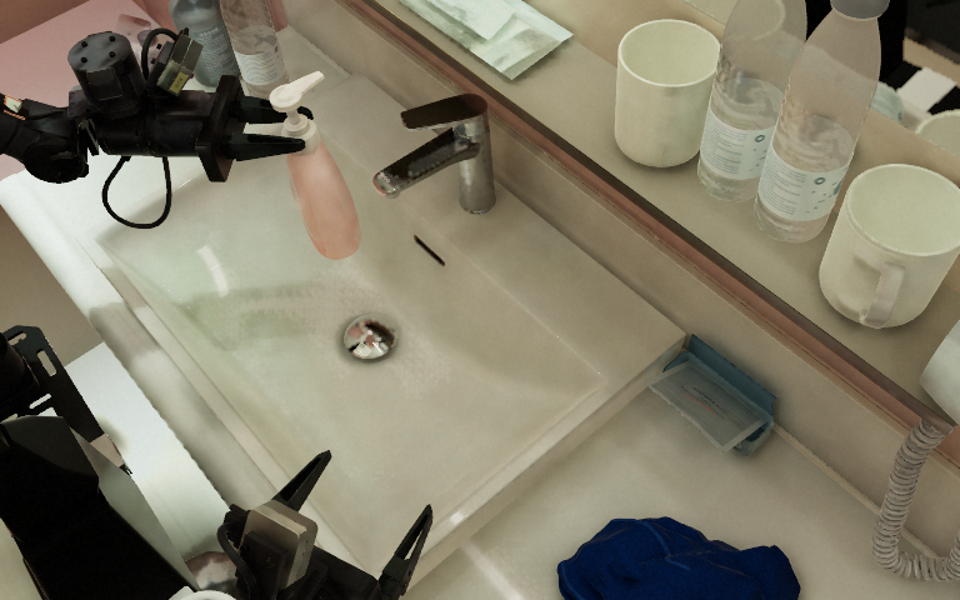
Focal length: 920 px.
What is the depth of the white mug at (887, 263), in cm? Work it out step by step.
Physical size ≈ 12.1 cm
Edge pixels: (866, 325), (922, 167)
Size in the image = √((922 − 866)² + (325 − 167)²) = 168 px
Distance = focal length × physical size / size in the image = 920 × 12.1 / 168 = 66.3 cm
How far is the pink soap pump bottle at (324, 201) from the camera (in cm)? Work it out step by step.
Physical size ≈ 5.9 cm
Edge pixels: (299, 213), (349, 191)
Size in the image = √((349 − 299)² + (213 − 191)²) = 55 px
Distance = focal length × physical size / size in the image = 920 × 5.9 / 55 = 98.7 cm
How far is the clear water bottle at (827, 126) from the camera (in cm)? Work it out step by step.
Physical size ≈ 5.7 cm
Edge pixels: (778, 111), (859, 136)
Size in the image = √((859 − 778)² + (136 − 111)²) = 85 px
Distance = focal length × physical size / size in the image = 920 × 5.7 / 85 = 61.7 cm
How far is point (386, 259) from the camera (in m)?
1.170
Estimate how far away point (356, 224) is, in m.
0.992
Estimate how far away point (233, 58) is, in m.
1.334
